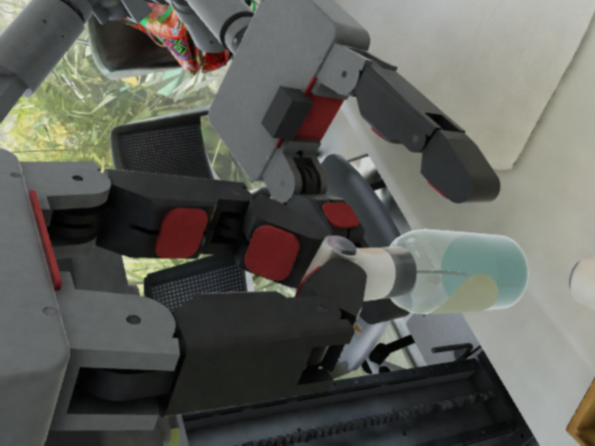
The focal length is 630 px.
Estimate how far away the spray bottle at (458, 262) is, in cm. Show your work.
True size ~ 6.0 cm
Edges: (458, 231), (460, 312)
Size in pixels = sqrt((460 - 458)**2 + (312 - 231)**2) = 81 px
Distance = focal length * true size / size in pixels = 630 * 6.0 / 81 = 46.7 cm
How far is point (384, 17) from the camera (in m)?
0.780
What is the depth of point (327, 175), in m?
1.614
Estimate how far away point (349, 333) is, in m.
0.317
